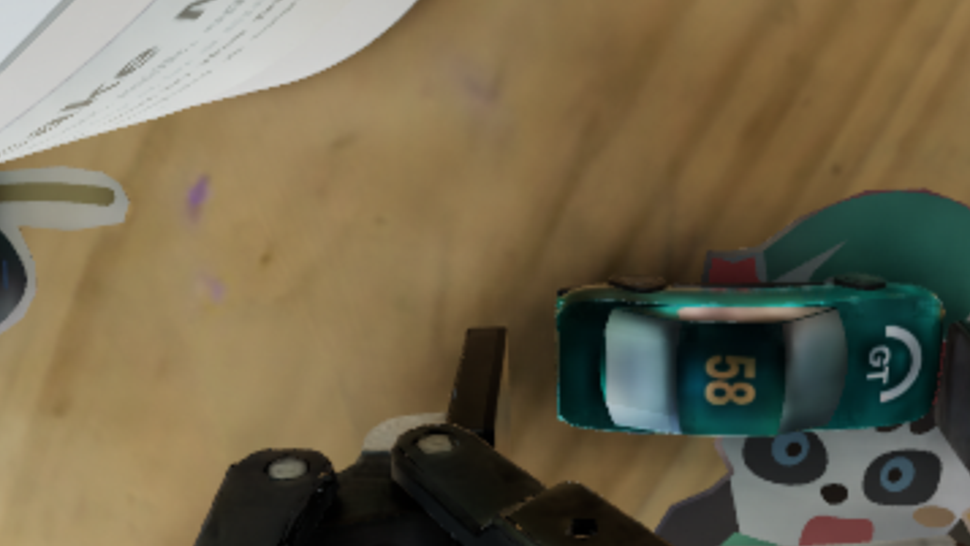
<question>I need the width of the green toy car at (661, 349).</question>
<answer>around 2.6 cm</answer>
